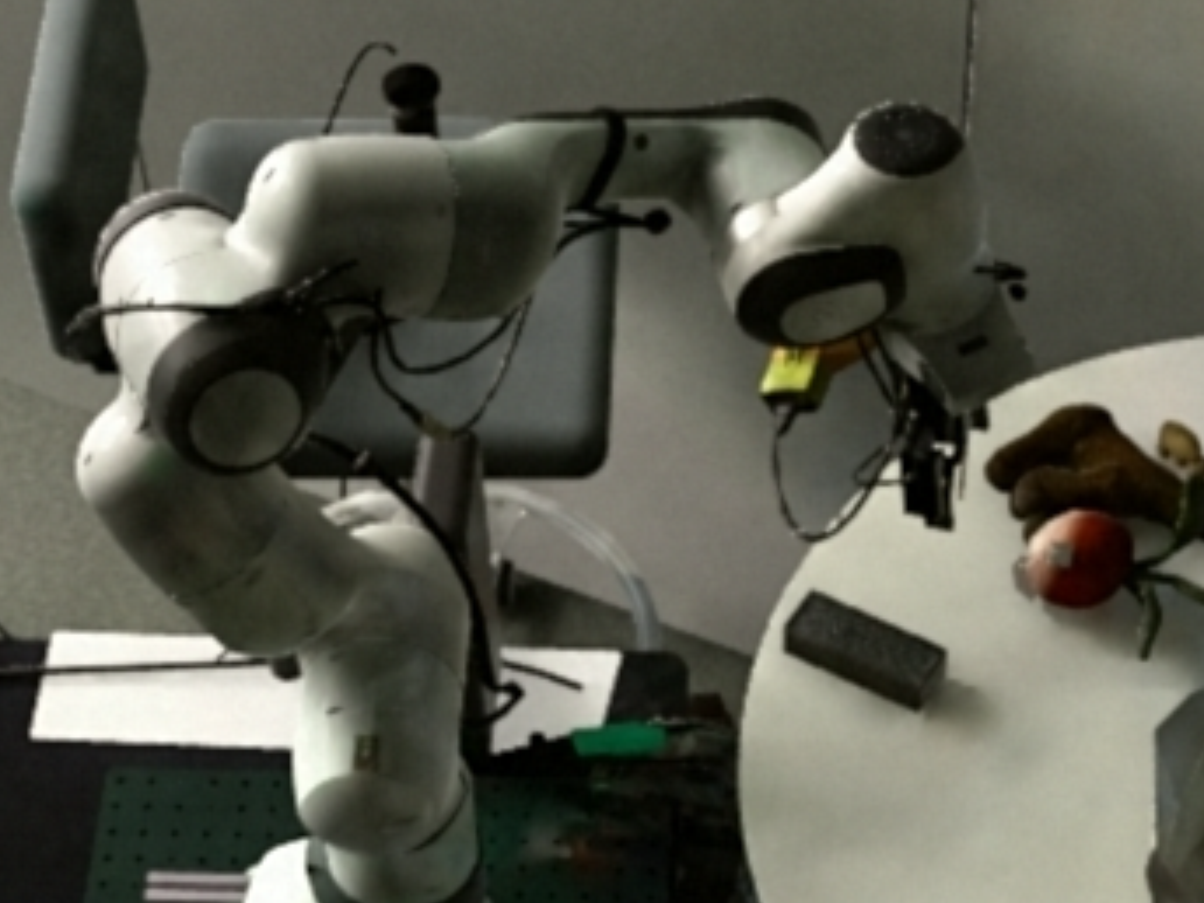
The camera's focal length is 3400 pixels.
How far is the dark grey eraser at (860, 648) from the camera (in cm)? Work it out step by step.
Physical size ≈ 13.2 cm
Opposite edges: (789, 616), (937, 683)
Apparent size = √((937 - 789)² + (683 - 616)²) = 162 px
Distance from the camera = focal length × physical size / apparent size = 3400 × 13.2 / 162 = 277.0 cm
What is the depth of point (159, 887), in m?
2.65
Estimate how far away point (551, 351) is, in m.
3.19
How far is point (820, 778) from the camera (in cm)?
263.4
